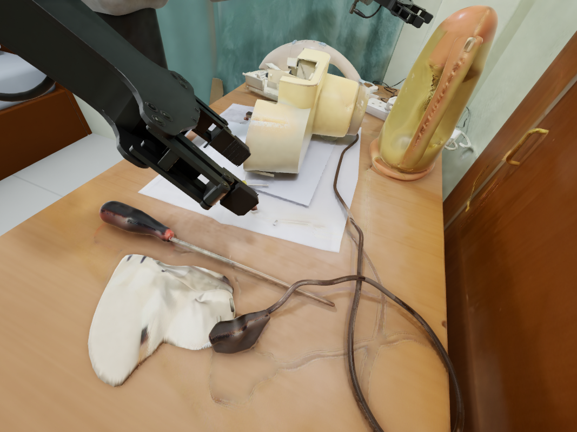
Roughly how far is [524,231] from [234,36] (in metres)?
1.108

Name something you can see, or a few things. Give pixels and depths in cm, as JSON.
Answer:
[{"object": "dark brown power cord", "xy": [229, 341], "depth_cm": 24.8}, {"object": "long screwdriver", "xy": [123, 214], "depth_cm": 33.7}, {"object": "yellow container", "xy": [438, 87], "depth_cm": 40.3}, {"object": "cream appliance housing", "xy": [304, 96], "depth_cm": 38.0}]

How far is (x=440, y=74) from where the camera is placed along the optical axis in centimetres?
42.2

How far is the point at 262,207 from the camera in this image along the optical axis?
423 millimetres

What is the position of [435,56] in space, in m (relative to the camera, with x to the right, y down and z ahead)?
(0.227, -0.251, 0.412)

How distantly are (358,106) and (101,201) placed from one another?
0.496 metres

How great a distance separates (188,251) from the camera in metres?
0.349

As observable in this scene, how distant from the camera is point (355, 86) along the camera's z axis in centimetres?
50.9

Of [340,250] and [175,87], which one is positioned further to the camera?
[340,250]

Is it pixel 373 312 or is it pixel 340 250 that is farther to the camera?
pixel 340 250

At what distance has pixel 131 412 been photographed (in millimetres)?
224

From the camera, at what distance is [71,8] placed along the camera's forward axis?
0.111 meters

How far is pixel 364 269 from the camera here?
0.364 m

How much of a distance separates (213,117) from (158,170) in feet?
0.273

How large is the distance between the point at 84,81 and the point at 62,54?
0.46 inches

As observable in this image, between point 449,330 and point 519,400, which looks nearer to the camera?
point 519,400

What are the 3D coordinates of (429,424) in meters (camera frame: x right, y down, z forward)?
(0.134, 0.200, 0.252)

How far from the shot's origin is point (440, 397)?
0.269m
